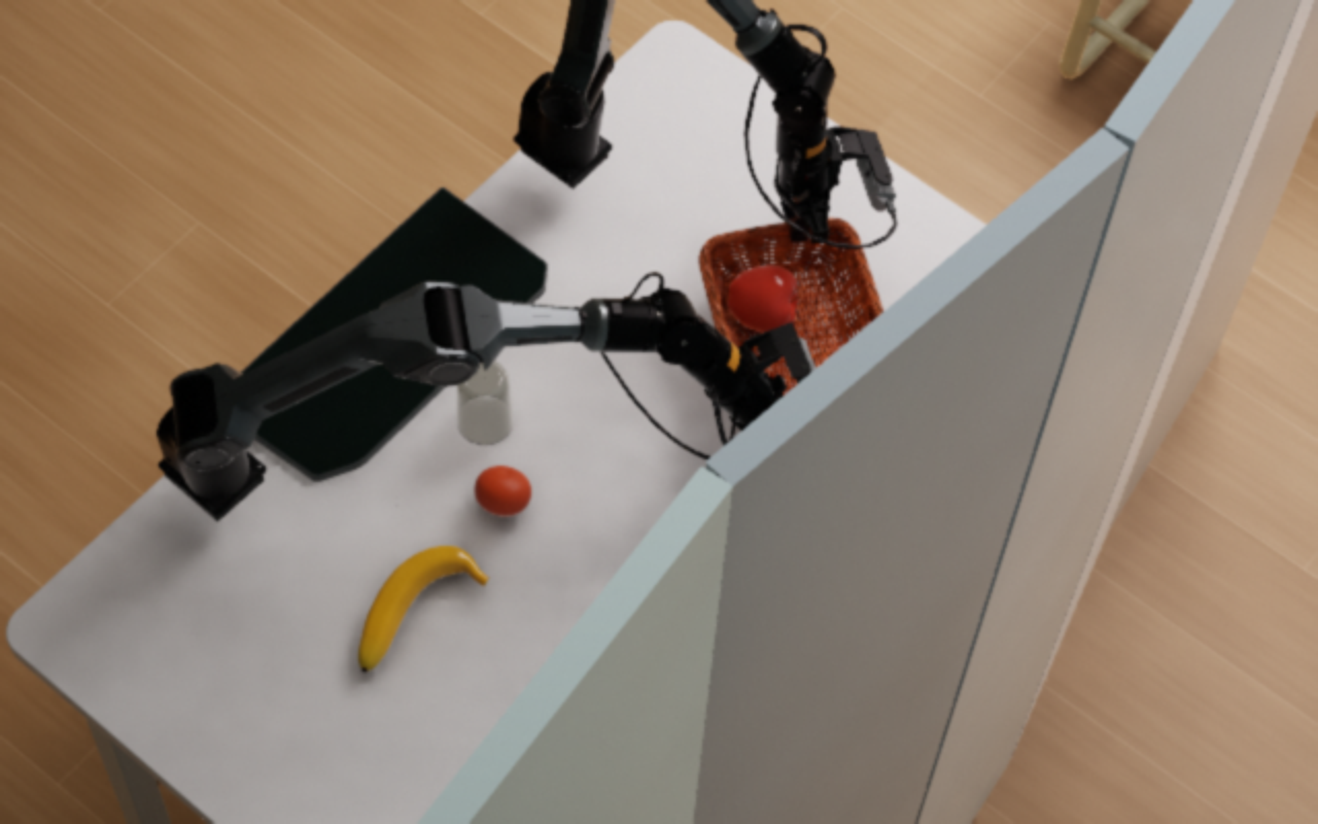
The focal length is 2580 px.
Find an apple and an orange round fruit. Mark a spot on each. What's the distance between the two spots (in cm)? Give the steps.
Apple: pixel (769, 299), depth ≈ 298.6 cm
Orange round fruit: pixel (511, 483), depth ≈ 290.6 cm
Gap in the image plane ≈ 36.0 cm
Depth gap = 298.6 - 290.6 = 8.0 cm
Straight-line distance = sqrt(gap in the image plane^2 + depth gap^2) = sqrt(36.0^2 + 8.0^2) = 36.9 cm
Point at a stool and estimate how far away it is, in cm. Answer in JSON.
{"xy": [1086, 21], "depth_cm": 407.7}
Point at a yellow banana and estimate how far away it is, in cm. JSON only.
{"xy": [402, 586], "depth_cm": 285.6}
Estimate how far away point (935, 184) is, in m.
4.125
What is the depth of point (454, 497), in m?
2.957
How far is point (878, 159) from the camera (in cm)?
296.4
